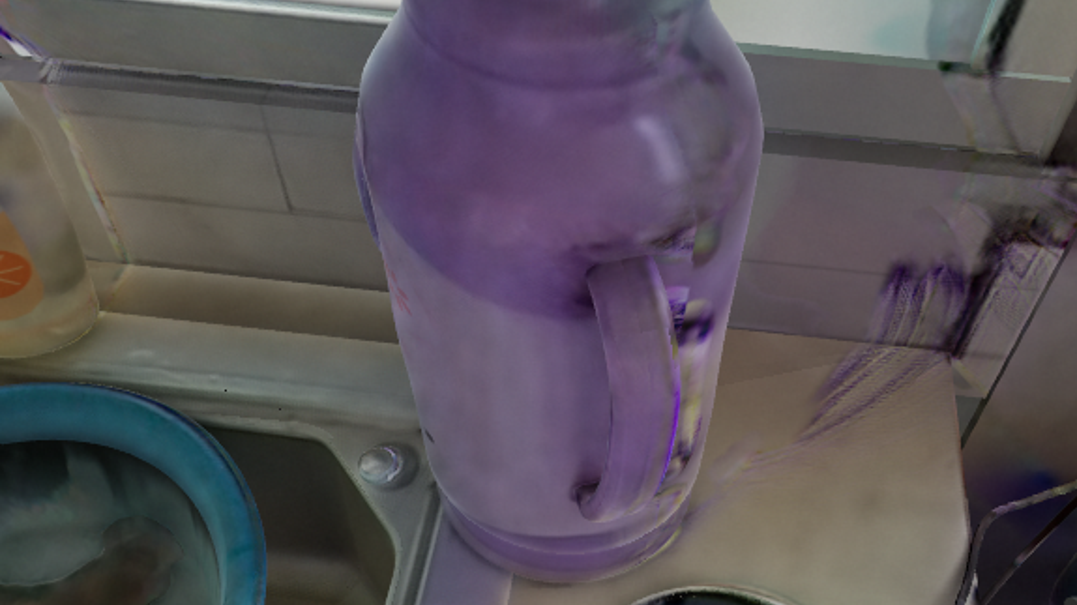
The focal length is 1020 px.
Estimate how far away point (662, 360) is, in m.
0.357
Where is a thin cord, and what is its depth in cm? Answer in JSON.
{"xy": [1049, 493], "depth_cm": 65.7}
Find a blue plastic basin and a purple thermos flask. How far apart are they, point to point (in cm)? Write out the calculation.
Blue plastic basin: pixel (139, 461), depth ≈ 64.1 cm
Purple thermos flask: pixel (542, 77), depth ≈ 33.2 cm
Difference across the image ≈ 32.1 cm
Depth difference = 64.1 − 33.2 = 30.9 cm
Straight-line distance = √(difference across the image² + depth difference²) = √(32.1² + 30.9²) = 44.6 cm
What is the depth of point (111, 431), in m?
0.642
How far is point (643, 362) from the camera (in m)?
0.356
